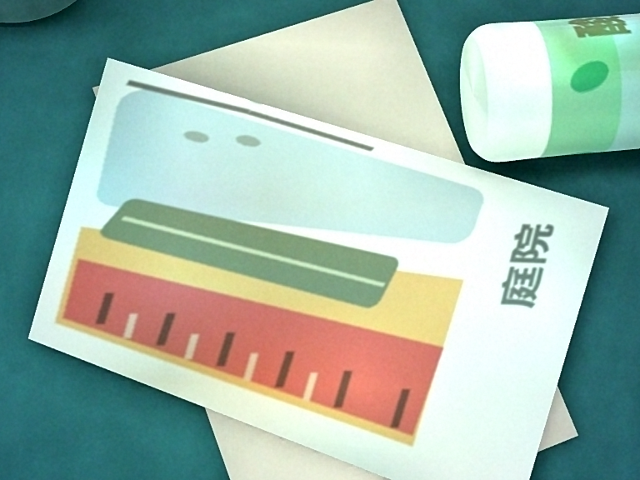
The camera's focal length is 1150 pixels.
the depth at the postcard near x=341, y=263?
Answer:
about 30.8 centimetres
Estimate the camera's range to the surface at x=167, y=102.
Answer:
about 32.1 centimetres
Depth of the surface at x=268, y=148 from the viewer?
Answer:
about 31.8 centimetres
